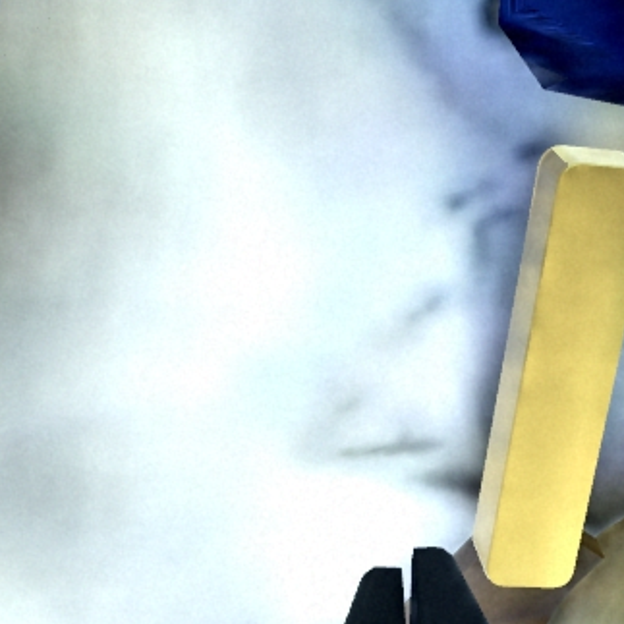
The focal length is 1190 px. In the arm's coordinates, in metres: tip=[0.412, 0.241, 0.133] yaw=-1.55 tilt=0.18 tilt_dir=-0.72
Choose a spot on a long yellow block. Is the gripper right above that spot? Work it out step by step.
Long yellow block: pixel (611, 223)
Where the gripper would land: (309, 163)
Offset right in the picture ≈ 0.052 m
Offset up in the picture ≈ -0.008 m
Picture right, in the arm's axes = (cos(yaw), sin(yaw)) = (cos(-1.55), sin(-1.55)) = (0.021, -1.000)
Picture up, in the arm's axes = (-sin(yaw), cos(yaw)) = (1.000, 0.021)
Move = offset right × picture right + offset up × picture up = 0.052 × (0.021, -1.000) + (-0.008) × (1.000, 0.021) = (-0.007, -0.052) m
New position = tip + move = (0.412, 0.241) + (-0.007, -0.052) = (0.405, 0.189) m
Distance to move = √((-0.007)² + (-0.052)²) = 0.052 m
Lined up (within 0.02 m)? 0.052 ≥ 0.02, so no
